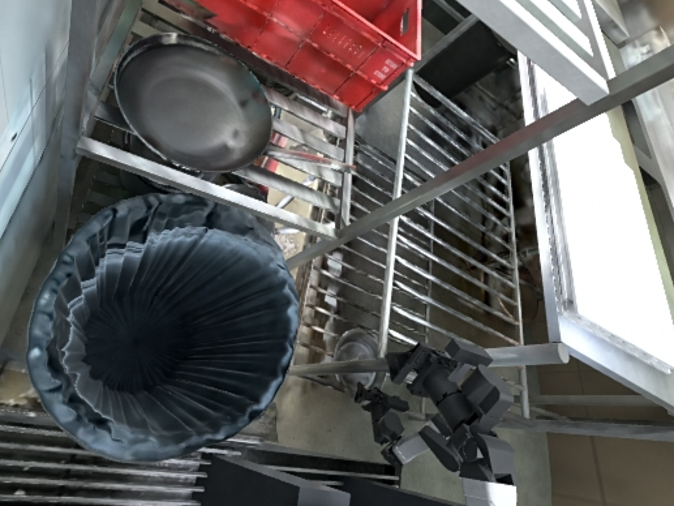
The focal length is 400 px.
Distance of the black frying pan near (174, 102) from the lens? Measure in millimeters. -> Around 804 mm.
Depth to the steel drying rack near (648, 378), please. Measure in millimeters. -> Its depth is about 974 mm.
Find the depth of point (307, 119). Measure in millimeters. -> Approximately 1022 mm.
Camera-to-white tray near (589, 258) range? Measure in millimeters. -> The camera is 876 mm from the white tray near (589, 258).
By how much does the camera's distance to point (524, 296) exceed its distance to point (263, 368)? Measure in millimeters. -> About 1721 mm further away.
